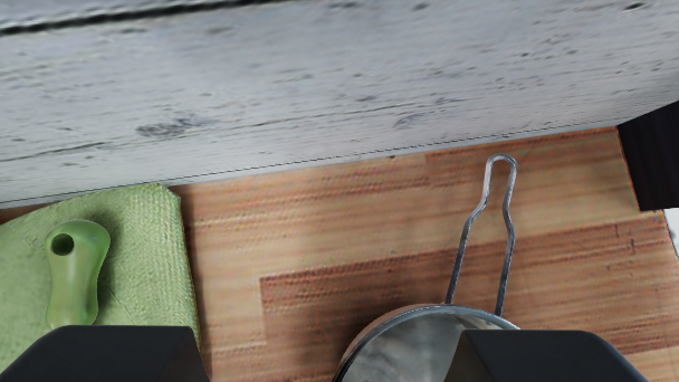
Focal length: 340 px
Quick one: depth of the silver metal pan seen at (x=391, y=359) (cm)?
15.8
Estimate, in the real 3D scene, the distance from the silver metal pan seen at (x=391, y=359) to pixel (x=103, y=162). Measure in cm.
14.4
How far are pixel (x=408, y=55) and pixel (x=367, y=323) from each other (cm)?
12.6
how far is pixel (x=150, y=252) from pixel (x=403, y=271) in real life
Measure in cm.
11.9
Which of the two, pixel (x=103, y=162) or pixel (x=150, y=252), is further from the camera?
pixel (x=150, y=252)
